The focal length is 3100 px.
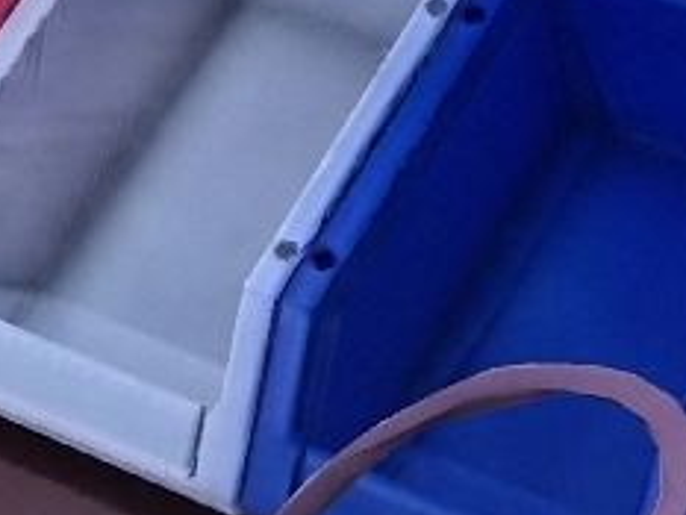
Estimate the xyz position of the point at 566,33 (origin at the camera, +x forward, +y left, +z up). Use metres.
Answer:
(0.901, -0.065, 0.065)

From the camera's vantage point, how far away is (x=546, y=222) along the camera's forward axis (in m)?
0.916

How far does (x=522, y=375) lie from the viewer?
56.0 centimetres

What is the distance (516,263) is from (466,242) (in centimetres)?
2.1

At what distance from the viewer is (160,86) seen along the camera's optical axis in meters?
0.960

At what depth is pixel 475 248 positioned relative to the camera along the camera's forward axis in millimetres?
905

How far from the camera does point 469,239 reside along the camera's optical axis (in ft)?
2.947

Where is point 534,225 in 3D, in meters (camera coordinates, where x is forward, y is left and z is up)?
(0.916, -0.056, 0.010)

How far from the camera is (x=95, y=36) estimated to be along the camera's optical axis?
2.997ft

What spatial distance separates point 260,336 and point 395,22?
154 millimetres

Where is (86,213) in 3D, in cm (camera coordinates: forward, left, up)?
(94.2, 7.8, 1.3)

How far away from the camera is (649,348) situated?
2.914 feet

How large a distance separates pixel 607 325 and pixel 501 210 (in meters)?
0.048

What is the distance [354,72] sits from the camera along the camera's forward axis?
3.135 ft

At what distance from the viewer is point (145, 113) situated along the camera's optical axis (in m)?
0.957
